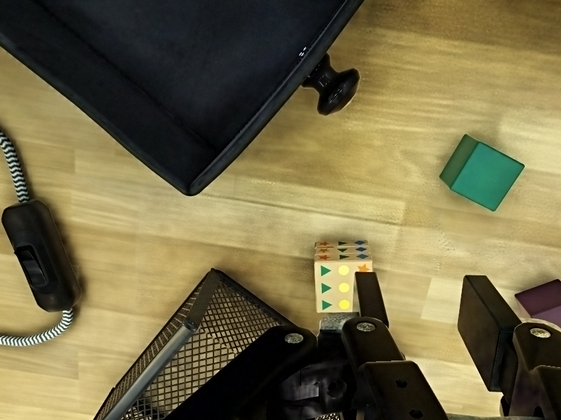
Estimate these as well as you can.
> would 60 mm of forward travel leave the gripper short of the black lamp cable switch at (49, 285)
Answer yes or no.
yes
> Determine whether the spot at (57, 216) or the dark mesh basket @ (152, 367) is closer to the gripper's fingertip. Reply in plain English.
For the spot at (57, 216) versus the dark mesh basket @ (152, 367), the item nearer the tool tip is the dark mesh basket @ (152, 367).
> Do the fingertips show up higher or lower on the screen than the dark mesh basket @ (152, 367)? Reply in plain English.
The fingertips are higher in the photo.
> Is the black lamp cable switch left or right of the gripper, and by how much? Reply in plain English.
Taken left-right from the claw, the black lamp cable switch is located 183 mm to the left.
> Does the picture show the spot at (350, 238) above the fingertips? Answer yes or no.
Yes.
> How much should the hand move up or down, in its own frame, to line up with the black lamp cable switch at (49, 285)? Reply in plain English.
For the arm to point straight at the black lamp cable switch at (49, 285), its up/down shift in the gripper frame is 37 mm down.
